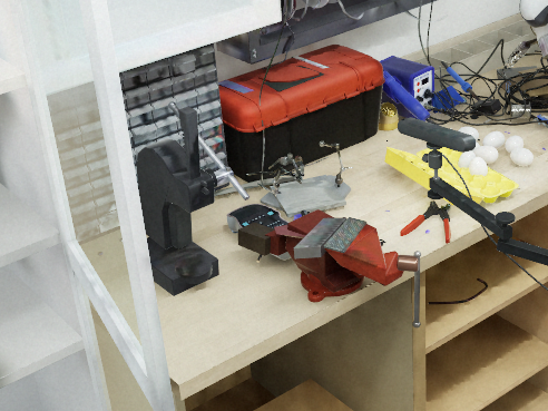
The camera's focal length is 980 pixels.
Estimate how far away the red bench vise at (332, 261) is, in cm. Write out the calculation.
True size ≈ 17.8 cm
Opposite edges: (324, 297), (344, 217)
Apparent size = √((344 - 324)² + (297 - 217)²) = 82 px
Distance = focal length × true size / apparent size = 980 × 17.8 / 82 = 212.7 cm
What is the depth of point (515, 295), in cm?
255.6
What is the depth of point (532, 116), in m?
2.74
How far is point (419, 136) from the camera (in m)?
1.88
